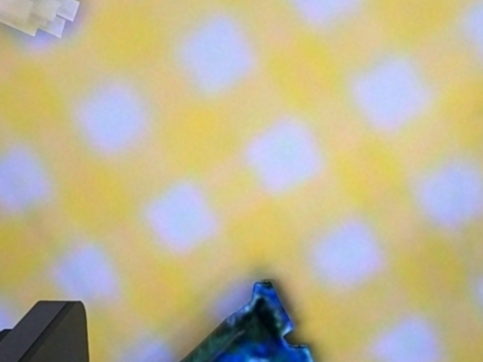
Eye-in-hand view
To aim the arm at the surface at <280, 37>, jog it 27 mm left and 35 mm up.
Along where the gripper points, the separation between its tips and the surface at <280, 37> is 224 mm.
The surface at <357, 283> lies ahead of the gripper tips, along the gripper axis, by 226 mm.
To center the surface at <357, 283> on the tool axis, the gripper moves 7 mm right and 76 mm down.
